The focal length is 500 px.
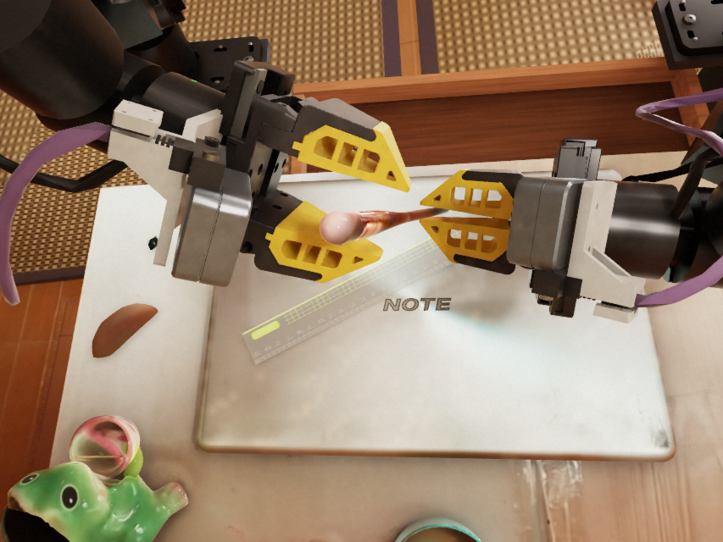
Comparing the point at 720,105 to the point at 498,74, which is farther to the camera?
the point at 498,74

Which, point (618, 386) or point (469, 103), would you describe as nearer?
point (618, 386)

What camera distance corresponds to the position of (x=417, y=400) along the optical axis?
396mm

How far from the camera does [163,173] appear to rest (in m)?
0.188

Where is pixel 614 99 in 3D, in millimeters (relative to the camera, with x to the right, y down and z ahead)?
(279, -189, 565)

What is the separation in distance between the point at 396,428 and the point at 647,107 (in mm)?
274

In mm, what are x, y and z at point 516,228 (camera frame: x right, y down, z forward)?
(72, -20, 237)

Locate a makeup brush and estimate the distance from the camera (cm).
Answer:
(338, 233), 22.9 cm

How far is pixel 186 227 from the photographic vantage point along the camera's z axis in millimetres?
190

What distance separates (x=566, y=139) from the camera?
0.297m

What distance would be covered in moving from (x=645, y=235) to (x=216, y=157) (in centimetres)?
23.1

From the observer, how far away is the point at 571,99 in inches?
22.45

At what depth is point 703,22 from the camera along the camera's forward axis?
0.503m

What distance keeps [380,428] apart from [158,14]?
0.396 metres

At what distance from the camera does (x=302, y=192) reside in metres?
0.470

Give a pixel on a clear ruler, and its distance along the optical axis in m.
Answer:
[393, 269], 0.434 m

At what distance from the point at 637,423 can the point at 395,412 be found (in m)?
0.178

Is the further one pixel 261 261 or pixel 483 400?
pixel 483 400

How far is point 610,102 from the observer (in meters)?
0.565
